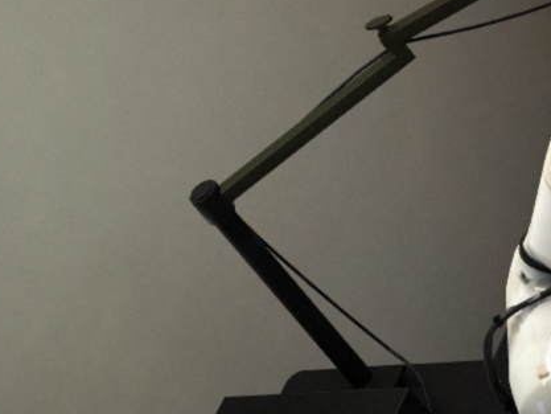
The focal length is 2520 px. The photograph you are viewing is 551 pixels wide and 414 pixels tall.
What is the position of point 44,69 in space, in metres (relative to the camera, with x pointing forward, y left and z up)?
(3.703, 0.339, 0.202)

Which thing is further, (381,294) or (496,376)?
(381,294)

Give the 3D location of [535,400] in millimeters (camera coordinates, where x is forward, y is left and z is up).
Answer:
(2344, -242, -179)

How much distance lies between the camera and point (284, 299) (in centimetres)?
311.8

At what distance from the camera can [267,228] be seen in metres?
4.027

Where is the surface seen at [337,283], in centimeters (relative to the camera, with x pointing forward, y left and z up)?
(413.9, -10.2, -12.6)

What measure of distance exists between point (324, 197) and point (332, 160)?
0.066 m

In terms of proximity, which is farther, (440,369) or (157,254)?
(157,254)

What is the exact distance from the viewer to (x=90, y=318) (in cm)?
372.8

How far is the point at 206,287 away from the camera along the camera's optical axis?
12.839 ft

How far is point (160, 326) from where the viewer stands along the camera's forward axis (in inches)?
150.89

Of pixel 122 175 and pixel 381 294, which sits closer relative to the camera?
pixel 122 175

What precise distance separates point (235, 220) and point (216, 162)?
0.907m

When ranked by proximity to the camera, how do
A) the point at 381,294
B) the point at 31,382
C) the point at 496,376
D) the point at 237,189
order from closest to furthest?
1. the point at 496,376
2. the point at 237,189
3. the point at 31,382
4. the point at 381,294

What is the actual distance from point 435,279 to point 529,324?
1.932m

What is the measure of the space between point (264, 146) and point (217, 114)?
116mm

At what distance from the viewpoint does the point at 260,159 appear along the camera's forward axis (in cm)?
303.2

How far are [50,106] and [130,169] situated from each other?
0.588 ft

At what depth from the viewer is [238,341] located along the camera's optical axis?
12.976 feet

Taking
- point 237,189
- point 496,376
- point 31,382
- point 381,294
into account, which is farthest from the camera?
point 381,294

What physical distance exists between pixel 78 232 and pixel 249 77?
460 millimetres

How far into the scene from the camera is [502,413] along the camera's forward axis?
303.5 centimetres

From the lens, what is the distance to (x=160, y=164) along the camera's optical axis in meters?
3.863
